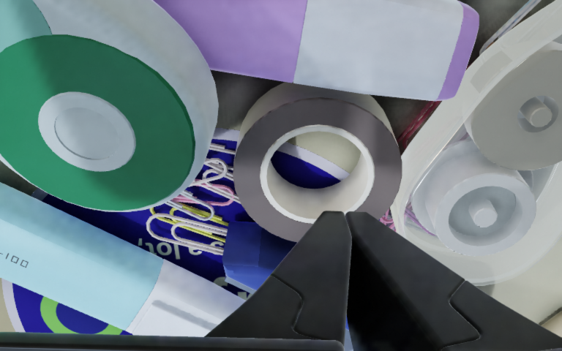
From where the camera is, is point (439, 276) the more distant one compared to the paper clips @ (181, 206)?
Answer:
no
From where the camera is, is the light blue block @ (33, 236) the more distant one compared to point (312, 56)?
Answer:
yes
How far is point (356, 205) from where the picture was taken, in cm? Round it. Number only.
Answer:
14
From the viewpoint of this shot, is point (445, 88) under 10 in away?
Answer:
yes
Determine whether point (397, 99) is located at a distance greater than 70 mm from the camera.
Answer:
yes
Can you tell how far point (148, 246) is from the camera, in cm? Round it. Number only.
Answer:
16
